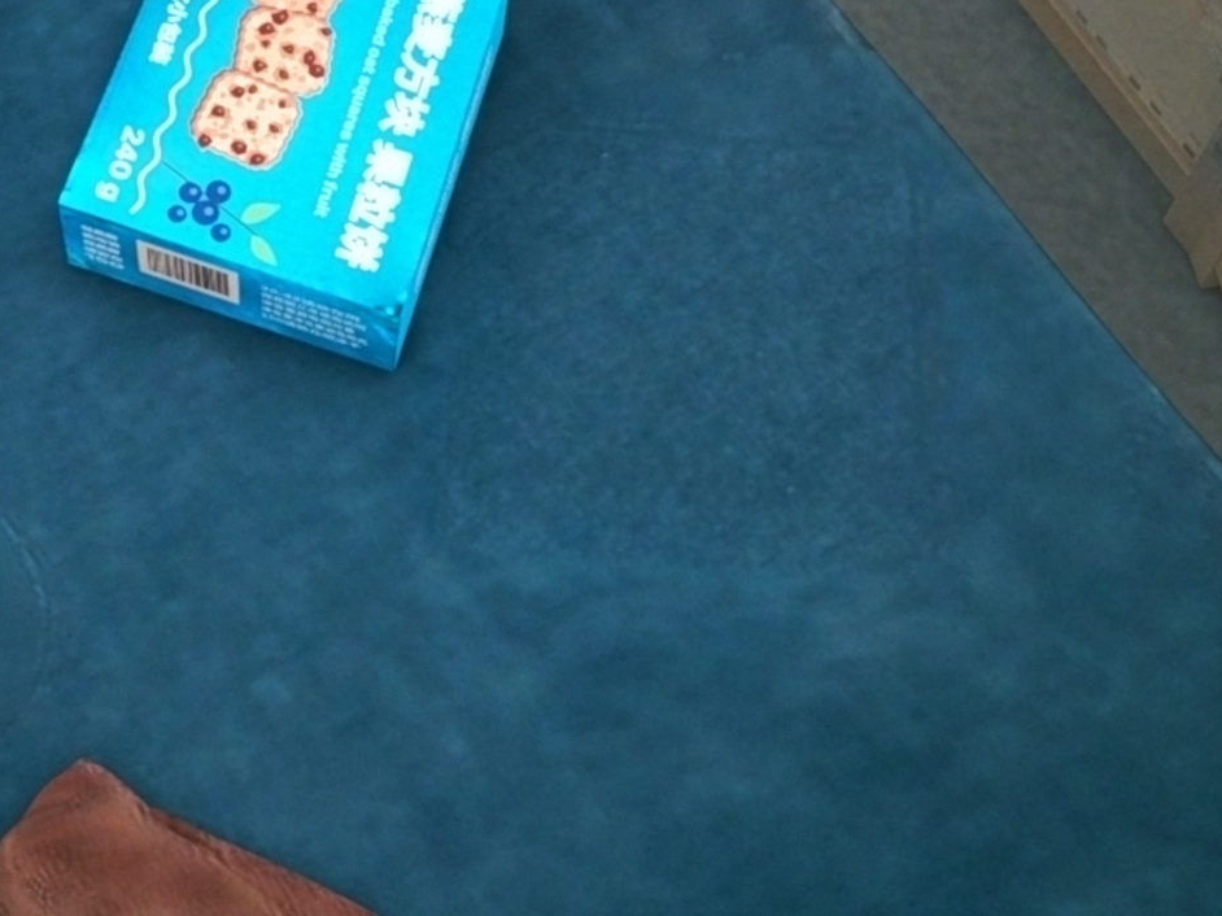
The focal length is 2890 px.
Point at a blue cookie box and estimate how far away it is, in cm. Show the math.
Pixel: (244, 60)
Edges: (118, 61), (457, 171)
Span in pixels = √((457 - 118)² + (171 - 61)²) = 356 px
True span ≈ 13.9 cm
Depth = focal length × true span / span in pixels = 2890 × 13.9 / 356 = 112.8 cm
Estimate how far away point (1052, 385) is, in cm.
113.2
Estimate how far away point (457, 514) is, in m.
1.095
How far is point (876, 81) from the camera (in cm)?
119.2
